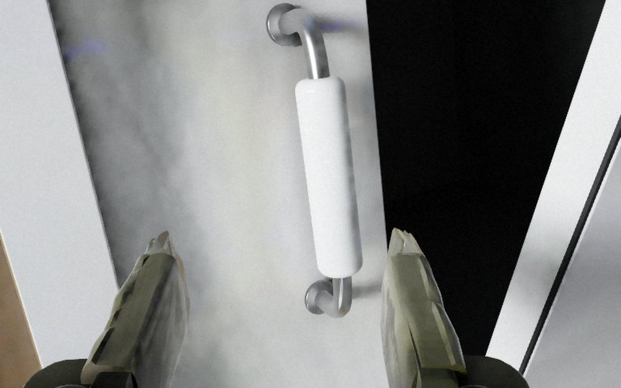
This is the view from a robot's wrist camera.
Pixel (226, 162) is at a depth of 21 cm.
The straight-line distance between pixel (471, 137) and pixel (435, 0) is 26 cm.
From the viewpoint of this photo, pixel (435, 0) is 97 cm away.
